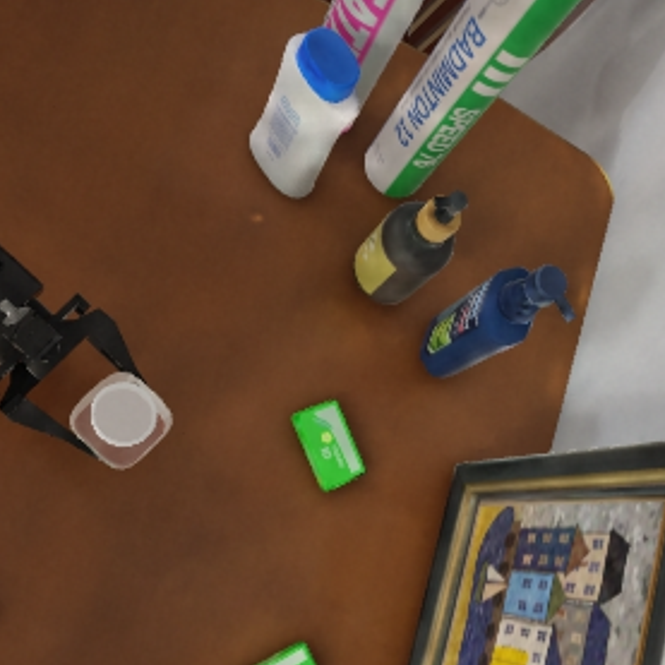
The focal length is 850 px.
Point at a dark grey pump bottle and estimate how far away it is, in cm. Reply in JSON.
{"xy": [375, 274], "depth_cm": 86.7}
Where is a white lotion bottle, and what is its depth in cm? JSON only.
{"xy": [325, 85], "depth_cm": 71.7}
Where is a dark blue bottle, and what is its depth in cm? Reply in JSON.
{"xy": [459, 342], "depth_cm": 84.4}
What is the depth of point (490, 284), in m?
0.80
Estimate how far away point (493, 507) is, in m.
0.88
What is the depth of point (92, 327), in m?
0.66
